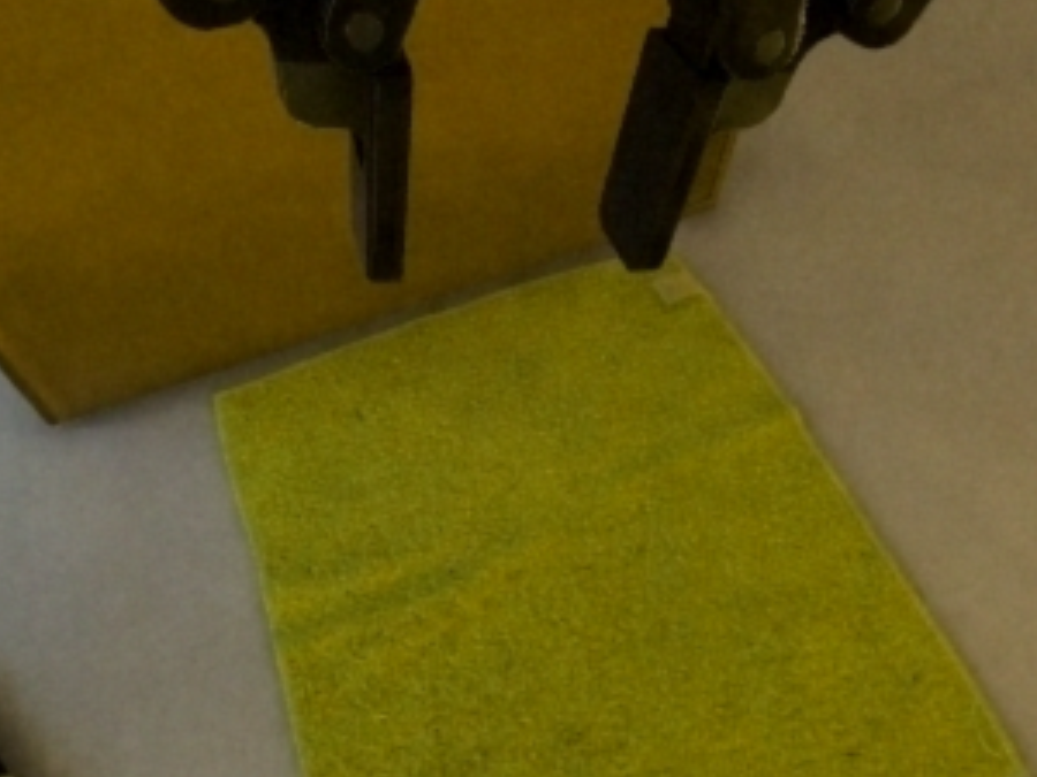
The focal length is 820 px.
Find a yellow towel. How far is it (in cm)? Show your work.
Position in the image: (658, 664)
Endpoints: (294, 740), (849, 494)
Apparent size = √((849 - 294)² + (740 - 494)²) = 607 px
Physical size ≈ 31.6 cm
Depth = focal length × physical size / apparent size = 820 × 31.6 / 607 = 42.7 cm
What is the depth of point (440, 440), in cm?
47.2
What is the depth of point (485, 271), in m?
0.523
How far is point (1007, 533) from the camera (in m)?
0.429
